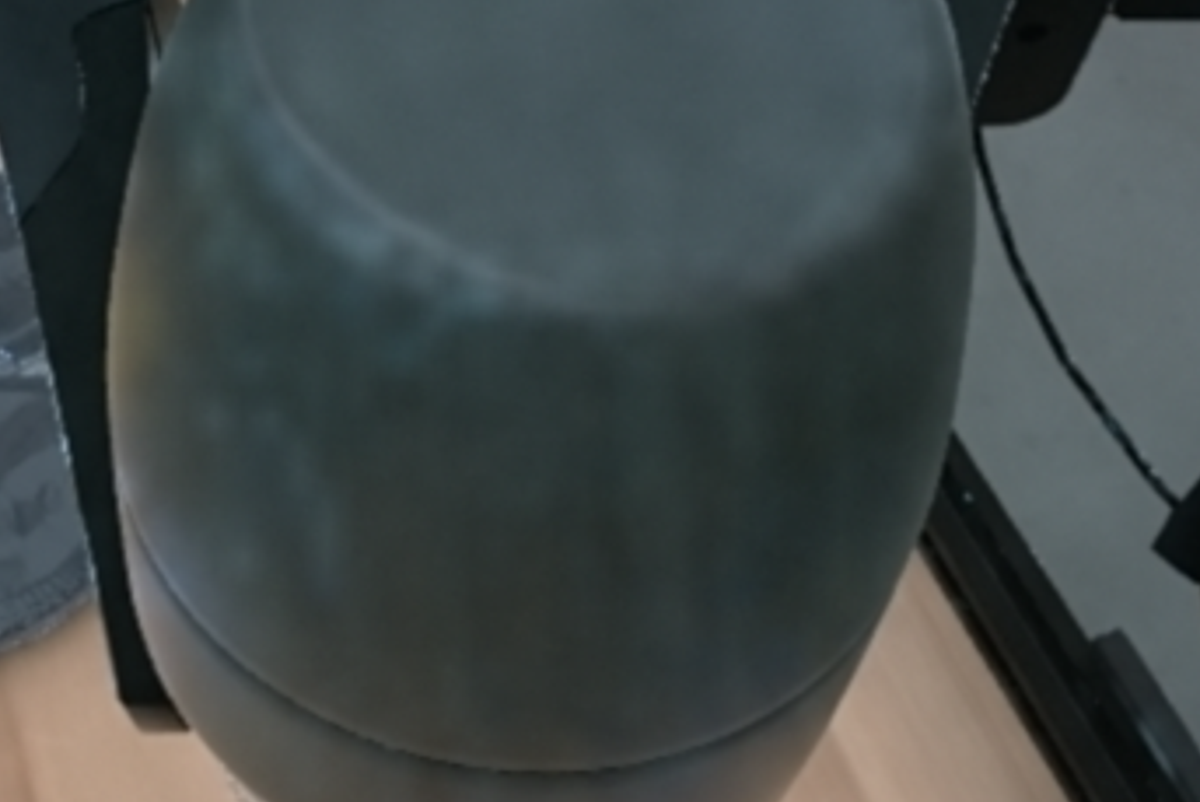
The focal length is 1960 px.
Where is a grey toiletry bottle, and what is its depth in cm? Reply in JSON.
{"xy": [446, 302], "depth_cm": 7.4}
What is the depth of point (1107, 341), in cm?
155.1
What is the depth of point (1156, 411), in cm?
151.2
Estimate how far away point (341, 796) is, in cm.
9.9
